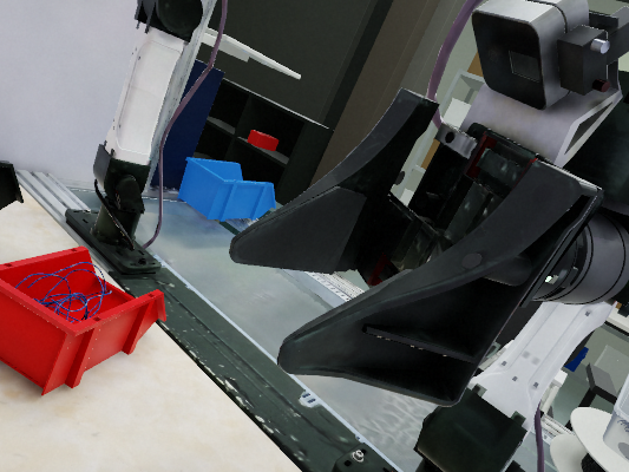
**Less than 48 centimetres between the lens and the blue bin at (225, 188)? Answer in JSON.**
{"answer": false}

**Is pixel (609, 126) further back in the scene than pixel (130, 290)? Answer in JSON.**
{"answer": false}

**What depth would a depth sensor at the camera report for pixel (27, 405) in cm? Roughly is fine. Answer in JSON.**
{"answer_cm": 43}

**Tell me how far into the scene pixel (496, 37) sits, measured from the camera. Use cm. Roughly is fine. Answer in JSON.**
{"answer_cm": 20}

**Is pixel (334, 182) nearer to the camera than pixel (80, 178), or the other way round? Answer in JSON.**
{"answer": "pixel (334, 182)"}

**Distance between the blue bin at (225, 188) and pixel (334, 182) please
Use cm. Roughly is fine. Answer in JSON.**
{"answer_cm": 95}

